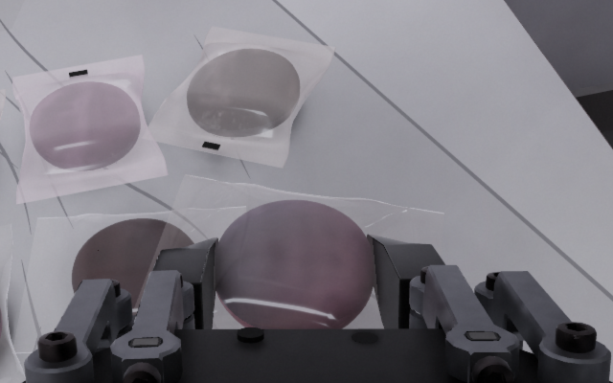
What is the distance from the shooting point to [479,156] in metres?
0.343

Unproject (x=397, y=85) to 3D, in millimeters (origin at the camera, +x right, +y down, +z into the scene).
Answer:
(41, -48, 374)

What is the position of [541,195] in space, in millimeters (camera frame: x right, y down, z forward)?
(93, 2, 328)

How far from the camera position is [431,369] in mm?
131

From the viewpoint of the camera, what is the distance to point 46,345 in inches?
4.57

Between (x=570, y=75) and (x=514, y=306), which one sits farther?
(x=570, y=75)

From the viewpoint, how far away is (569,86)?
1268 mm

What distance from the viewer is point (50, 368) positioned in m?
0.115

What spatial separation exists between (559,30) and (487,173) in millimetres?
912

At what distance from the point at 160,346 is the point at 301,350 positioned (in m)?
0.026

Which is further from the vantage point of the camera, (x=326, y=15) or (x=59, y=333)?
(x=326, y=15)

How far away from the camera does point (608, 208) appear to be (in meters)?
0.324

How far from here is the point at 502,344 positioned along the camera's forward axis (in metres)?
0.124

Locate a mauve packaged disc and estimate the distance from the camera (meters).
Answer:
(86,118), 0.324 meters

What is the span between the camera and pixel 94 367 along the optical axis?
129 mm

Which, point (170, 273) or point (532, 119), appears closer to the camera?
point (170, 273)

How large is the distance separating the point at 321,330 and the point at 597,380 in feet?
0.154

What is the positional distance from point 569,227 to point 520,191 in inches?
0.95
